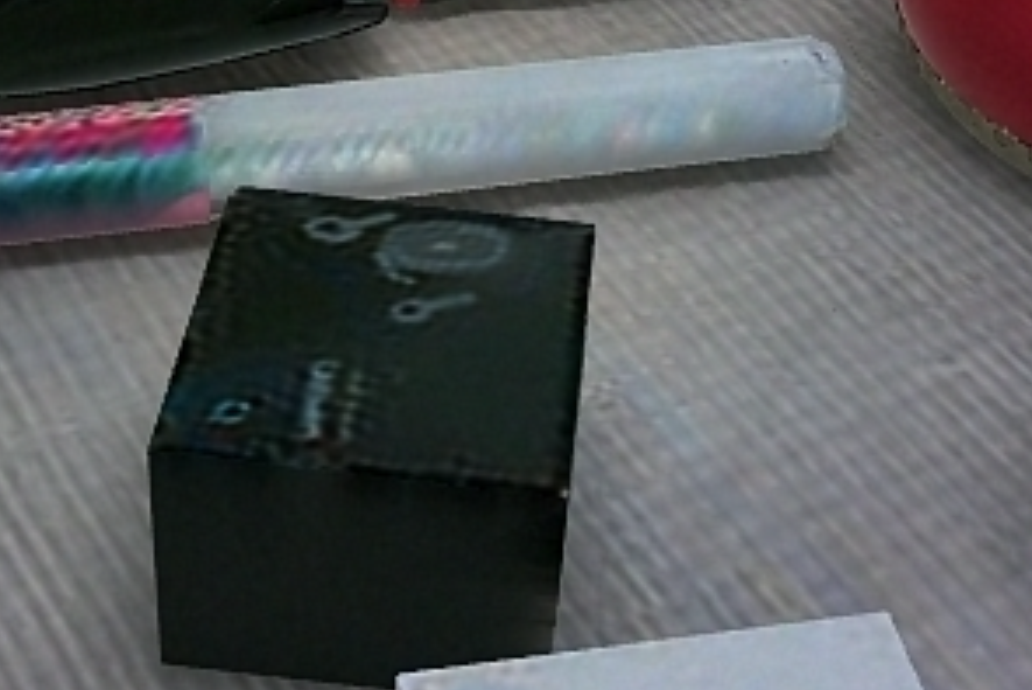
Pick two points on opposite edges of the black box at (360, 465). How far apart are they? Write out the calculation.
Real span ≈ 13.0 cm
Edges: (337, 682), (389, 203)
Apparent span = √((389 − 337)² + (682 − 203)²) = 482 px
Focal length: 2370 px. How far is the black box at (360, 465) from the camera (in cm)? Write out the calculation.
Distance = focal length × real span / apparent span = 2370 × 13.0 / 482 = 63.9 cm
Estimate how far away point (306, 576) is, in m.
0.599
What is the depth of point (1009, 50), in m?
0.771
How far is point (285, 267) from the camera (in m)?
0.638
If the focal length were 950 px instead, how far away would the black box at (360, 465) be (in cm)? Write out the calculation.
Distance = focal length × real span / apparent span = 950 × 13.0 / 482 = 25.6 cm
